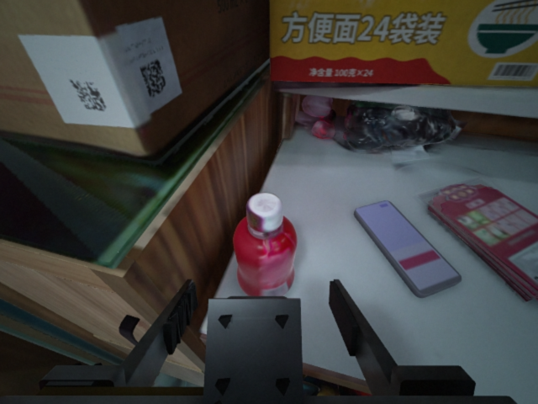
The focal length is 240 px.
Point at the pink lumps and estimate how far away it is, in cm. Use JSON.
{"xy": [326, 122], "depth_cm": 55.5}
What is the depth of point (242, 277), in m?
0.288
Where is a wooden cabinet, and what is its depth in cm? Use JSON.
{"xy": [122, 318], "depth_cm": 30.0}
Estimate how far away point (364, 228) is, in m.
0.378
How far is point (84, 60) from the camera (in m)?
0.191
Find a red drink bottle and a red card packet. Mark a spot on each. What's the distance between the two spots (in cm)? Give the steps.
Red drink bottle: pixel (269, 249), depth ≈ 23.3 cm
Red card packet: pixel (494, 214), depth ≈ 37.9 cm
Gap across the image ≈ 36.1 cm
Depth gap = 37.9 - 23.3 = 14.6 cm
Total distance = √(gap across the image² + depth gap²) = √(36.1² + 14.6²) = 38.9 cm
